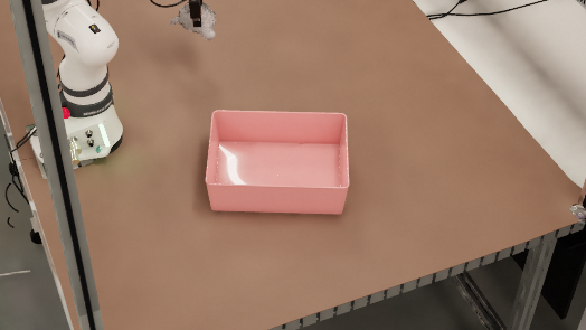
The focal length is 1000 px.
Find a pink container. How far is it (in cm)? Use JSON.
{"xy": [310, 163], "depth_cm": 242.7}
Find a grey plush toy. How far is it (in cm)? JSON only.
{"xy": [186, 19], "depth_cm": 257.7}
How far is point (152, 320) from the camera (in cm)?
211.5
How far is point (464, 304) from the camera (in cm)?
302.0
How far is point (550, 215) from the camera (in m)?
2.30
